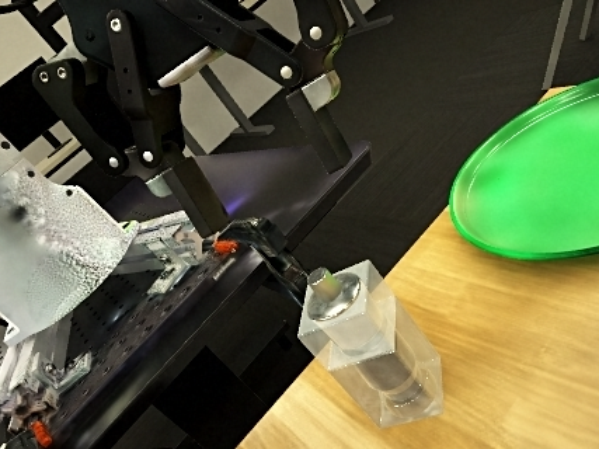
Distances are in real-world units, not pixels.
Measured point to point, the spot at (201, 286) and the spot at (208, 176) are 14.3 inches apart.
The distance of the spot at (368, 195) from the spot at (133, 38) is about 74.8 inches.
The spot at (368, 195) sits 82.1 inches from the camera.
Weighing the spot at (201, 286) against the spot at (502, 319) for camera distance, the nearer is the spot at (502, 319).
